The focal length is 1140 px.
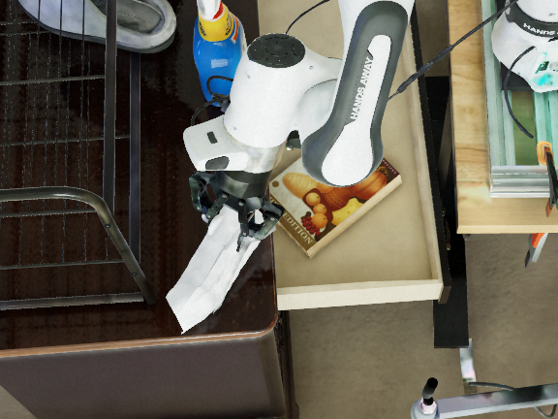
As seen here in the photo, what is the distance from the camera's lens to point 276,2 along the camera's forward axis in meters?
2.003

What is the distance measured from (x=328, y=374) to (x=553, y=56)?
0.945m

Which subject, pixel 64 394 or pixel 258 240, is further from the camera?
pixel 64 394

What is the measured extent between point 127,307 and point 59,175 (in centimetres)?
24.5

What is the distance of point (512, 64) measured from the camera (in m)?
1.750

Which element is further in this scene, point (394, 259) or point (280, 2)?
point (280, 2)

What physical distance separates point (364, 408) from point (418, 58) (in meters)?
0.847

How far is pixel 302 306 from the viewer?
1787 millimetres

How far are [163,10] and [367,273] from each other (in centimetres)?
51.7

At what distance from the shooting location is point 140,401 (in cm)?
209.1

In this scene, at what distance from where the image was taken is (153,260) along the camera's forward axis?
66.98 inches

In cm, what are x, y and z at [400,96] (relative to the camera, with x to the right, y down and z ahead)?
(20.4, -18.9, 192.2)

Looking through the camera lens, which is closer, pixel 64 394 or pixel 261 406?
pixel 64 394

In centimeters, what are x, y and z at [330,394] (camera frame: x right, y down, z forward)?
(10.9, 38.8, 240.6)

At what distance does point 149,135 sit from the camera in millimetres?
1782

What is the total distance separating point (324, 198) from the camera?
182.8 cm

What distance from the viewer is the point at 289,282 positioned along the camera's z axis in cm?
180.4
